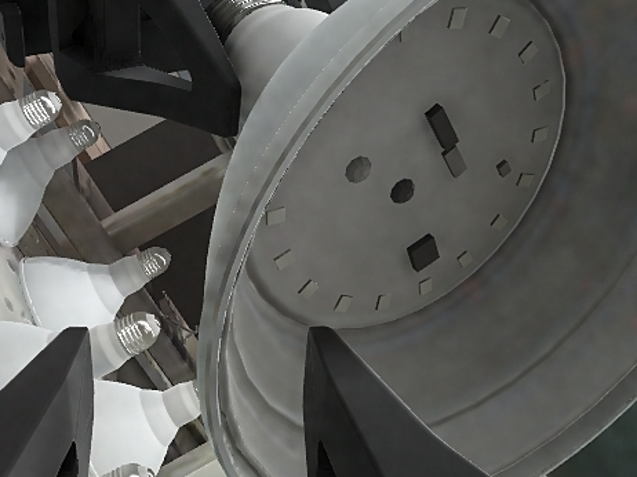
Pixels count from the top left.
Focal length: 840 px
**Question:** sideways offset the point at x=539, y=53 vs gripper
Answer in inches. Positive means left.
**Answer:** -2.6

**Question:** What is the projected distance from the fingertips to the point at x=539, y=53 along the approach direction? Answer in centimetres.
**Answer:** 6.4

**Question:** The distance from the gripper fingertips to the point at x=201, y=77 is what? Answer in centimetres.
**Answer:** 9.4

